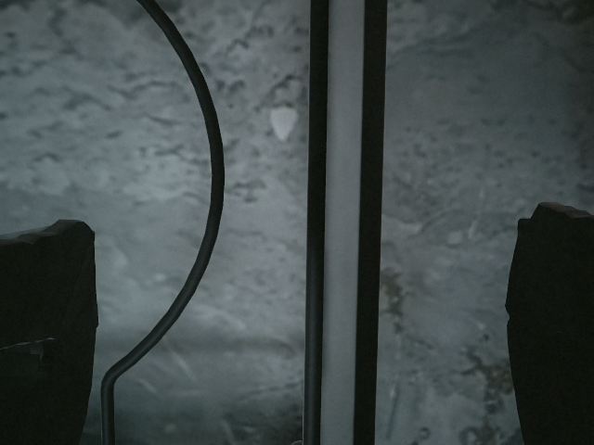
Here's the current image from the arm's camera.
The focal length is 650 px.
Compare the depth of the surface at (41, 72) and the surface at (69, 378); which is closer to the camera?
the surface at (69, 378)

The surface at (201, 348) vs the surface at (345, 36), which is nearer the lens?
the surface at (345, 36)

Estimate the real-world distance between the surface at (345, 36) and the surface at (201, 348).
7.8 centimetres

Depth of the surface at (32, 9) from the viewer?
11.9 centimetres

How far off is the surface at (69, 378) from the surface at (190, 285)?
3.4 centimetres

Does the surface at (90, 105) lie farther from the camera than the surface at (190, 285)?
yes

